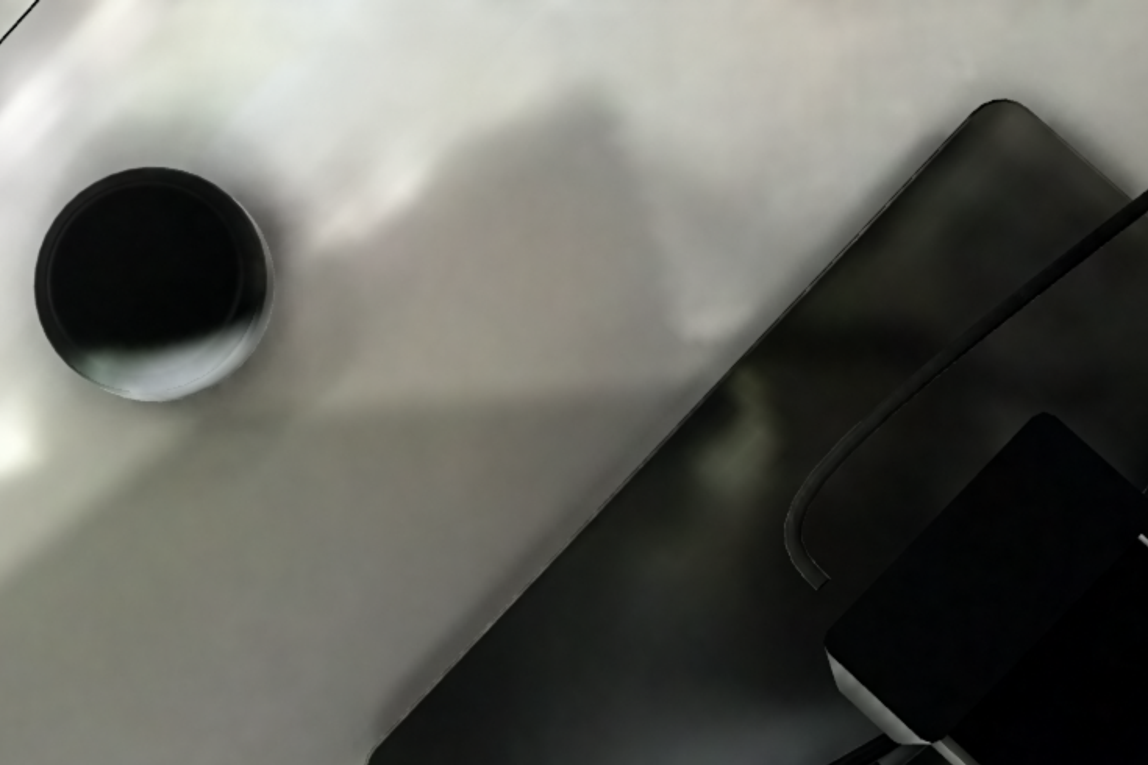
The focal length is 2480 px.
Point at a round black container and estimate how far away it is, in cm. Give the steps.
Location: (128, 309)
Edges: (69, 201), (237, 369)
Size in the image = √((237 - 69)² + (369 - 201)²) = 238 px
Actual size ≈ 6.5 cm
Distance = focal length · actual size / size in the image = 2480 · 6.5 / 238 = 67.7 cm
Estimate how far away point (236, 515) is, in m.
0.69
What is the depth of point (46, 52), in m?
0.71
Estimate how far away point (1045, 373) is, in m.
0.65
